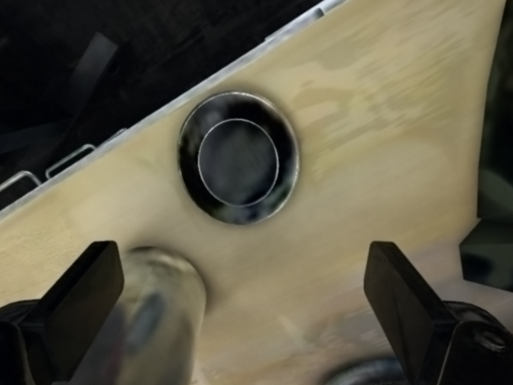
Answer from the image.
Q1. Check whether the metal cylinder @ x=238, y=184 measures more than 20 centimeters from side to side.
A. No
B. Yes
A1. A. No

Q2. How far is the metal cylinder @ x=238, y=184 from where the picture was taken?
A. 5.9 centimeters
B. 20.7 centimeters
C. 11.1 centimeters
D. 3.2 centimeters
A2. B. 20.7 centimeters

